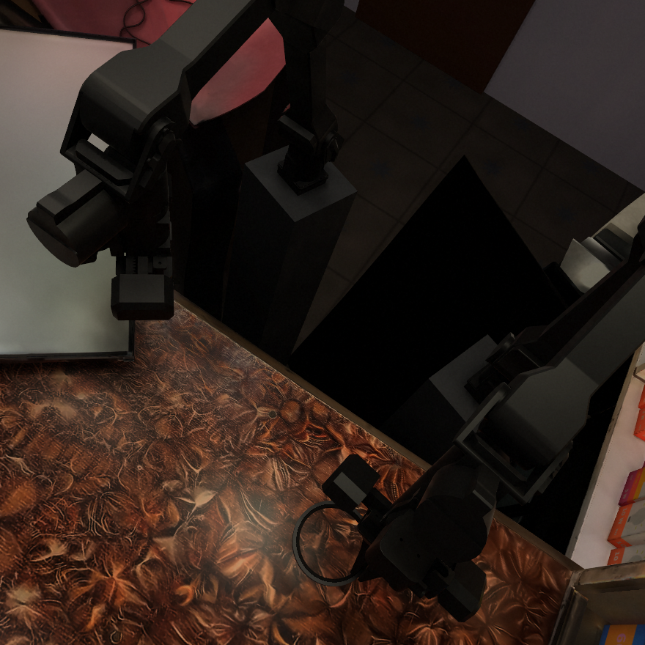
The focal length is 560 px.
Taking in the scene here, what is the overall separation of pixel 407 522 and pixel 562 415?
0.166 m

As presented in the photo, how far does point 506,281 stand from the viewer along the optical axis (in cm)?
126.3

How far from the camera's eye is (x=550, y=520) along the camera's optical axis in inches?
51.08

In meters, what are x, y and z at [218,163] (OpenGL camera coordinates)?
(-0.244, 0.373, -1.331)

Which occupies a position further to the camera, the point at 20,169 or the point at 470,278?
the point at 470,278

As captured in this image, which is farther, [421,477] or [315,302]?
[315,302]

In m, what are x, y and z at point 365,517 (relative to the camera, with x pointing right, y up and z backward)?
(0.044, -0.199, -0.557)

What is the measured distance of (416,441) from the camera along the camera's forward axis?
939 mm

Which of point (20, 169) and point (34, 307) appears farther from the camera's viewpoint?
point (20, 169)

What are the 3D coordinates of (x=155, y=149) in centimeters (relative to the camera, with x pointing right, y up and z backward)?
(-13.6, 14.0, -45.8)

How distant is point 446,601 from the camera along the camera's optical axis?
514mm

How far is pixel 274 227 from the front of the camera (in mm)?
973

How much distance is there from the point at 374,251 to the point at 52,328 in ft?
5.996

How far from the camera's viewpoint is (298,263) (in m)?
1.058

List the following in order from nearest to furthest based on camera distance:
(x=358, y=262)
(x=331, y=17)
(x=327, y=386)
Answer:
(x=331, y=17), (x=327, y=386), (x=358, y=262)

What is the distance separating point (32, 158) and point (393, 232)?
1832mm

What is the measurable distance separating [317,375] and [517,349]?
1.250m

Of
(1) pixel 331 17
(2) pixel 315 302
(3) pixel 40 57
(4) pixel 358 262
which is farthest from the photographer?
(4) pixel 358 262

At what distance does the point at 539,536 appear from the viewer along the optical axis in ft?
4.243

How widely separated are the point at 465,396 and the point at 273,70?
99.7 centimetres

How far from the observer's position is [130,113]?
439 mm

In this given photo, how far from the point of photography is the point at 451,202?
1358mm

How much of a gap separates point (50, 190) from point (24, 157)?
6.8 centimetres
